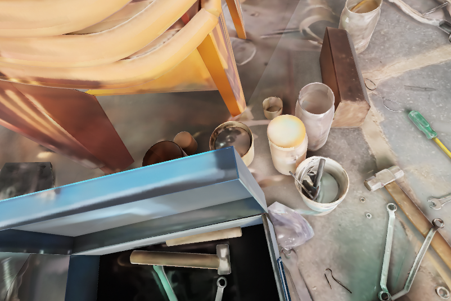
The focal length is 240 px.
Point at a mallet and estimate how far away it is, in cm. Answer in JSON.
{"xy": [220, 264], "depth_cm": 53.5}
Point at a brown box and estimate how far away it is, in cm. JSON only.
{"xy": [338, 65], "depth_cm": 65.2}
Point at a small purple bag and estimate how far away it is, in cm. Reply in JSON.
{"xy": [284, 220], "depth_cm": 62.7}
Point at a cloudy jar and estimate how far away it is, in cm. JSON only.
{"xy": [309, 109], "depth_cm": 69.1}
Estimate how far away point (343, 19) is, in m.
0.729
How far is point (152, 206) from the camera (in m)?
0.457
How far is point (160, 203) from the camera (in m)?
0.449
